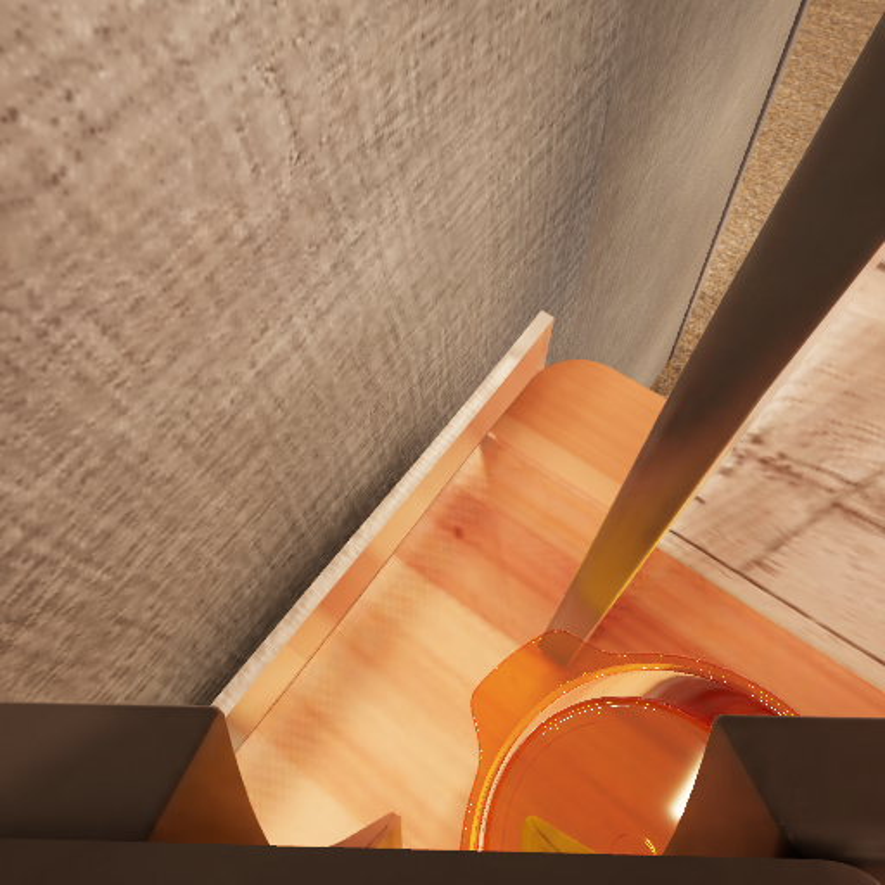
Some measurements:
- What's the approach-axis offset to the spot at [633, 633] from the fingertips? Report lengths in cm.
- About 5.5 cm along the axis.
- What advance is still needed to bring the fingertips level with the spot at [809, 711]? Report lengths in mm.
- Around 41 mm forward.
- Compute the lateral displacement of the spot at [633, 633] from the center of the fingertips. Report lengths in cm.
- For the spot at [633, 633]: 4.7 cm right.
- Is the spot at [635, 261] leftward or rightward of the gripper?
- I'd say right.
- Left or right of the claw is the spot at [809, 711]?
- For the spot at [809, 711], it's right.
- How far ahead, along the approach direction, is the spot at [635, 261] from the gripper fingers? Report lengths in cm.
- The spot at [635, 261] is 35.0 cm ahead.
